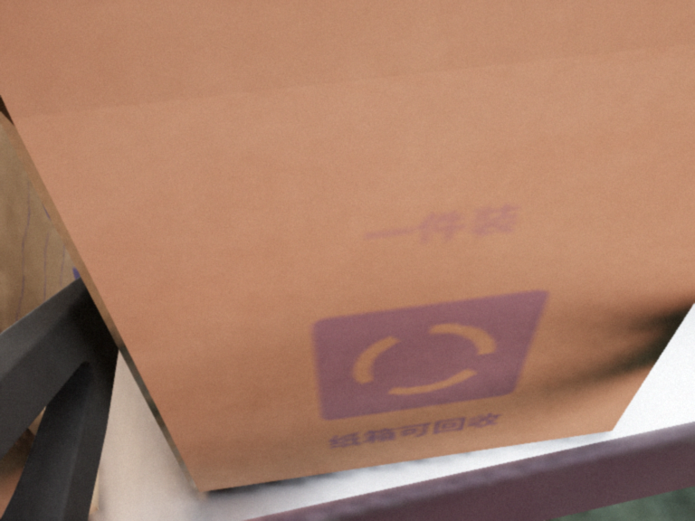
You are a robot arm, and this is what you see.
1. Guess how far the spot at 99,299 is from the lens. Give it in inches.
Roughly 3.6 inches.
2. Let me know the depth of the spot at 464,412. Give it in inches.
Roughly 5.2 inches.
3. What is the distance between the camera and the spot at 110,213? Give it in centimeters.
Roughly 7.9 centimeters from the viewpoint.
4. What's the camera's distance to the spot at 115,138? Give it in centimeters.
Maybe 7.1 centimeters.
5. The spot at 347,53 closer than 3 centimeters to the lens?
No
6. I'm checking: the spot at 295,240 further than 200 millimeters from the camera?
No
